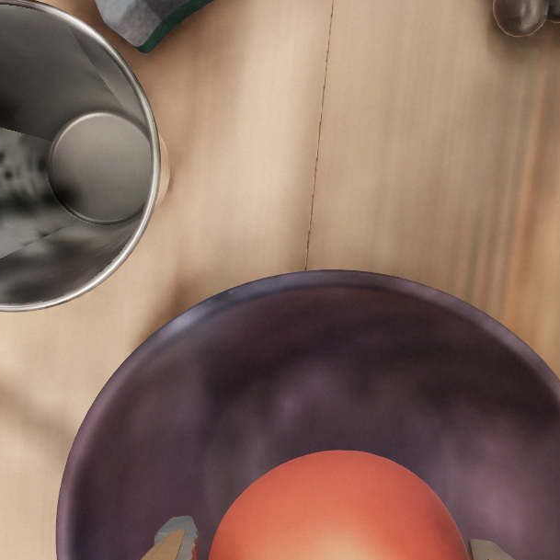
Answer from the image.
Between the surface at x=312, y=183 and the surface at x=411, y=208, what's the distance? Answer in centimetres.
Straight-line distance, the surface at x=312, y=183 to the surface at x=411, y=208: 3.6 centimeters.
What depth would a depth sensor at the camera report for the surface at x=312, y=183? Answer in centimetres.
From the viewpoint of this photo, the surface at x=312, y=183 is 21.2 centimeters away.
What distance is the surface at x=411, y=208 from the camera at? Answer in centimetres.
The z-distance from the camera to the surface at x=411, y=208 is 21.3 centimeters.
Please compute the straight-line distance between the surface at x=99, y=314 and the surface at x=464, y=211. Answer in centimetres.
The distance of the surface at x=99, y=314 from the surface at x=464, y=211 is about 13.6 centimeters.
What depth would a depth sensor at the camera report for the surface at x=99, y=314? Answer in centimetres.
The range from the camera to the surface at x=99, y=314 is 22.2 centimeters.
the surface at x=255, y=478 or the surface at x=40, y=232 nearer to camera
Of the surface at x=255, y=478 and the surface at x=40, y=232, the camera is closer to the surface at x=40, y=232.
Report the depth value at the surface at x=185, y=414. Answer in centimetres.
The surface at x=185, y=414 appears at a camera distance of 21.3 centimeters.
